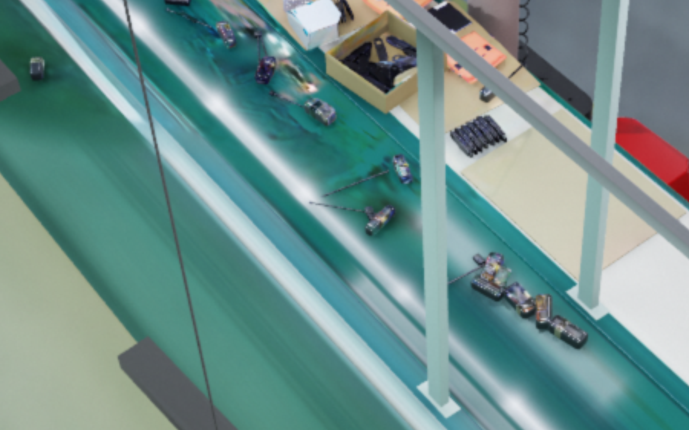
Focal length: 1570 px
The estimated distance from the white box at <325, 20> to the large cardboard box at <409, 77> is 1.1 feet.
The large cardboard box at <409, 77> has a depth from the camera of 14.1 feet.
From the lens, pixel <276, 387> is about 12.3 feet away.
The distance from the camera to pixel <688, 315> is 12.5 feet.
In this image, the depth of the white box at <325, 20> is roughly 14.8 feet.
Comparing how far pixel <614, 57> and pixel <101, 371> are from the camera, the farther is pixel <101, 371>.
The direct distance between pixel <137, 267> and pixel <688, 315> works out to 4.5 feet.
